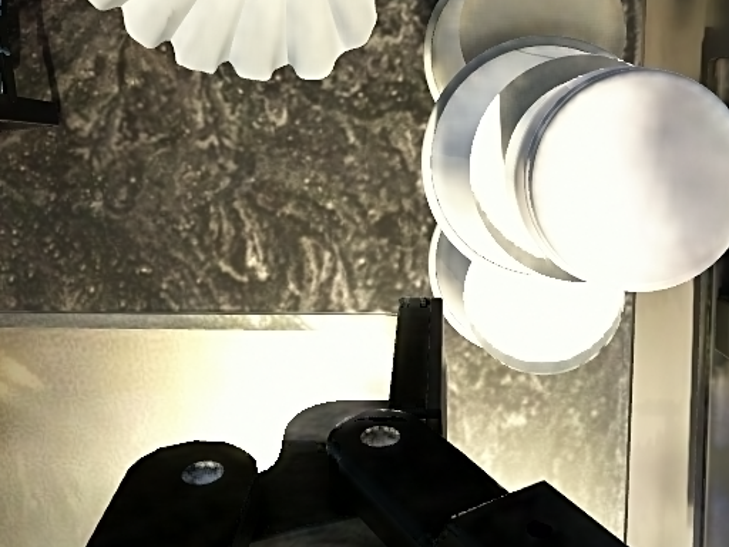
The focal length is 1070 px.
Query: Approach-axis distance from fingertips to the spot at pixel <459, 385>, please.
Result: 295 millimetres
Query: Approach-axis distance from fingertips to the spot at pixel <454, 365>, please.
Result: 298 millimetres
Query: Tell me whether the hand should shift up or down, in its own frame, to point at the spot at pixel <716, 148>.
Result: up
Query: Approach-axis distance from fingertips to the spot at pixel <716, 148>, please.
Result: 51 millimetres
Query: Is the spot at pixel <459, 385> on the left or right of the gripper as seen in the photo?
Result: left
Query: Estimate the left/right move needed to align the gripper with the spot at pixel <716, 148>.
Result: 18 millimetres to the right
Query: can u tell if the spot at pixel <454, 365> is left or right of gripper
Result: left
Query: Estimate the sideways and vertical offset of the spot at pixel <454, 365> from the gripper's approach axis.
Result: 30 millimetres to the left, then 161 millimetres down
